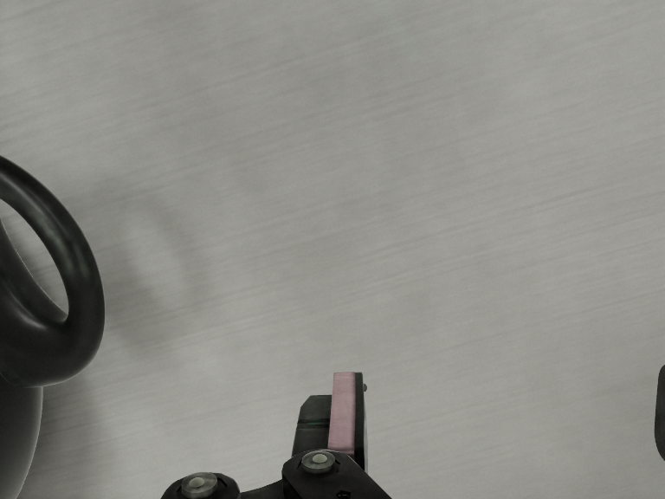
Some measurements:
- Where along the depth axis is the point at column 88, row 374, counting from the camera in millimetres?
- 337 millimeters or so.
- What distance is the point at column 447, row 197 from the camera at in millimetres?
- About 307 millimeters from the camera.
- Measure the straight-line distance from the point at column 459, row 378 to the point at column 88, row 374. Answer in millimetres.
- That's roughly 174 millimeters.
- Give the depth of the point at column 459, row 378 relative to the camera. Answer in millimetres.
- Around 332 millimeters.
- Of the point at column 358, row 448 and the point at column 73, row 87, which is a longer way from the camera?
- The point at column 73, row 87 is the farther one.
